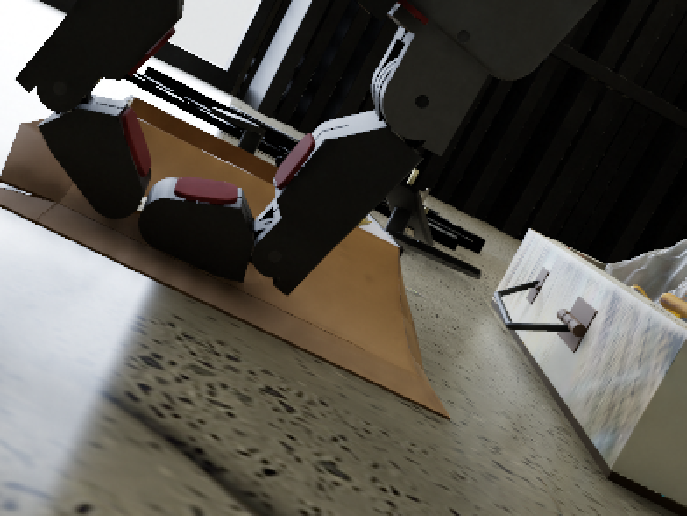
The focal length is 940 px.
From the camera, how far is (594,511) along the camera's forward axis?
414 millimetres

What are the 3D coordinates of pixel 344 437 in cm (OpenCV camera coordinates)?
(0.0, 6.3, 33.4)

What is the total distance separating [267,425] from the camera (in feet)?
1.002

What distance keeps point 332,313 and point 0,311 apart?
0.748ft

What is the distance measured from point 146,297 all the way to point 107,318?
1.91 inches

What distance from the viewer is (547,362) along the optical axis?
2.181 ft

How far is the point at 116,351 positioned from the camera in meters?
0.296

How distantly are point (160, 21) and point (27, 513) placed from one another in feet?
0.847

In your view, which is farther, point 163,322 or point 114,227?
point 114,227

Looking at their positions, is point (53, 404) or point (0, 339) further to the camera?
point (0, 339)

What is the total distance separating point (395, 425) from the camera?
0.381 m

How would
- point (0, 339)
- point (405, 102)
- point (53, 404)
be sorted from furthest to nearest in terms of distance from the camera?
point (405, 102) → point (0, 339) → point (53, 404)

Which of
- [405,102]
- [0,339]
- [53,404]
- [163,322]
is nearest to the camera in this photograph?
[53,404]

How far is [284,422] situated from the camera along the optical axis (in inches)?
12.49

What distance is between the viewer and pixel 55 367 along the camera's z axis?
0.850 feet

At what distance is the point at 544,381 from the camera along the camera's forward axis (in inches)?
25.79

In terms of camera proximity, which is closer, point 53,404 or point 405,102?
point 53,404

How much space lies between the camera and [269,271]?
434 millimetres

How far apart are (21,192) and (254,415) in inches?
7.41

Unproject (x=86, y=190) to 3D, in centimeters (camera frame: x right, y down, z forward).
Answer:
(-11.6, -3.1, 41.5)

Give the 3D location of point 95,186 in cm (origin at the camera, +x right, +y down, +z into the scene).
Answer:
(-11.2, -3.2, 41.5)

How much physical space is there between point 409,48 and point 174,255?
0.139 meters

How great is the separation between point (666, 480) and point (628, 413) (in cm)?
3.5
